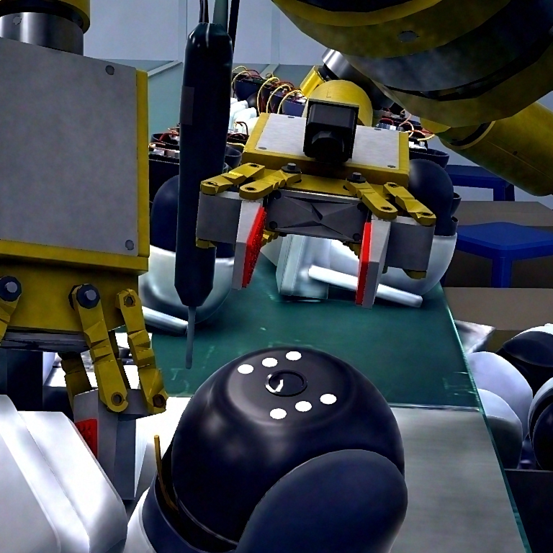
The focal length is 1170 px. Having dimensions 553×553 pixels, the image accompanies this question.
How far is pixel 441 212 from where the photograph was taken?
1272mm

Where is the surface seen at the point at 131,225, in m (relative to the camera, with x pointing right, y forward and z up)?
(-0.063, 0.504, 0.022)

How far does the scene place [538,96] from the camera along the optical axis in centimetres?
34.4

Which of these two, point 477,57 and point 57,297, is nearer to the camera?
point 477,57

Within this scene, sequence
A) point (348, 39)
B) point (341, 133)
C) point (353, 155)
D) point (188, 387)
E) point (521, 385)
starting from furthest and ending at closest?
point (521, 385) → point (188, 387) → point (353, 155) → point (341, 133) → point (348, 39)

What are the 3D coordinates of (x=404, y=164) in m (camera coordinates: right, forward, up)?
(0.070, 0.644, 0.062)

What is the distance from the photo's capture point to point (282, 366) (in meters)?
0.50

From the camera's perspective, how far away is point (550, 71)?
337 millimetres

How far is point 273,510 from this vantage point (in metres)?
0.46

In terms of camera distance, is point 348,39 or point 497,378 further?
point 497,378

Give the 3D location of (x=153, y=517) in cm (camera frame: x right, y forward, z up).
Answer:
(-5.3, 50.1, -10.3)

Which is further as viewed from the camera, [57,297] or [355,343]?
[355,343]

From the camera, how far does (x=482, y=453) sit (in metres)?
0.87

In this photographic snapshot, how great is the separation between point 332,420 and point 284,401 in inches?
0.89

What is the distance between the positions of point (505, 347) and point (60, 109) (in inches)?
38.86

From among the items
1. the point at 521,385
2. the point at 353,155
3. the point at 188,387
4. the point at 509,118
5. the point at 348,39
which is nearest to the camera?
the point at 348,39

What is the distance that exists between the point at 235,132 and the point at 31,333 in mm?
937

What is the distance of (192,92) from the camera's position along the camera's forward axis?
0.83 metres

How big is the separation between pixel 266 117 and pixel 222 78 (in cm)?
13.5

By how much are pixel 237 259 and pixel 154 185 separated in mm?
629

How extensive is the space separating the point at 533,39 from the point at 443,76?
0.03m

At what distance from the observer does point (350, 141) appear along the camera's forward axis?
611 mm

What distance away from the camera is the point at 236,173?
1.980 ft
